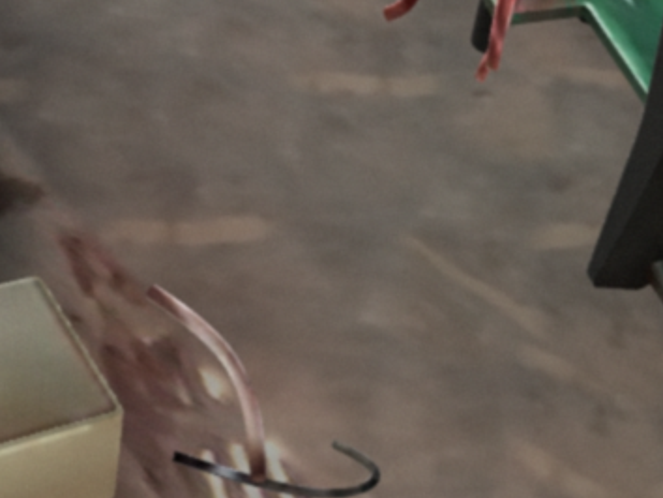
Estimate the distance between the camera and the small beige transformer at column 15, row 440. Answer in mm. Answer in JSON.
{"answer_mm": 205}
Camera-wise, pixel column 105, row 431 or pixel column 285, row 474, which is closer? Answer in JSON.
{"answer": "pixel column 105, row 431"}
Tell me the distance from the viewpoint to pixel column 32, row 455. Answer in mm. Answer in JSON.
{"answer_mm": 209}
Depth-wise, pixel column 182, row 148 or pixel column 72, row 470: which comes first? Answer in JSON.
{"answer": "pixel column 72, row 470"}
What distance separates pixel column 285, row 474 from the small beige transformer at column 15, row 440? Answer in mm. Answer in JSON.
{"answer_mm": 71}
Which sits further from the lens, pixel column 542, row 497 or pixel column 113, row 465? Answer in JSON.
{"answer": "pixel column 542, row 497"}
